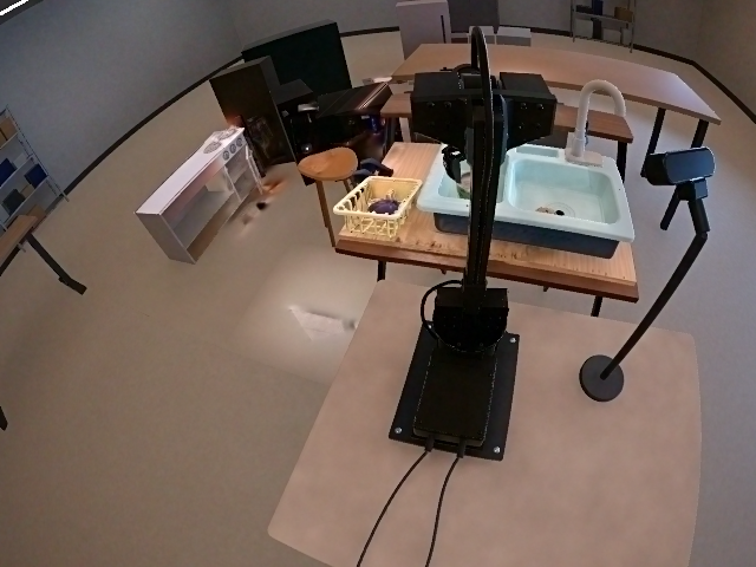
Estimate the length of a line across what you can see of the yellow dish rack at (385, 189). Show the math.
Actual size ≈ 13.7 cm
Edge pixels: (340, 201), (409, 208)
Apparent size = √((409 − 340)² + (208 − 201)²) = 69 px
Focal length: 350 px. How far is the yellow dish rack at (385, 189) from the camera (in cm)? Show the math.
Distance from the camera = focal length × actual size ÷ apparent size = 350 × 13.7 ÷ 69 = 69.5 cm
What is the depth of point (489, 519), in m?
0.36
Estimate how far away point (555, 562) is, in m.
0.30
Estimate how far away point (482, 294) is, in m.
0.38
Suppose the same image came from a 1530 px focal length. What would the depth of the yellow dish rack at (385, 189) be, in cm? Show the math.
Distance from the camera = focal length × actual size ÷ apparent size = 1530 × 13.7 ÷ 69 = 303.8 cm
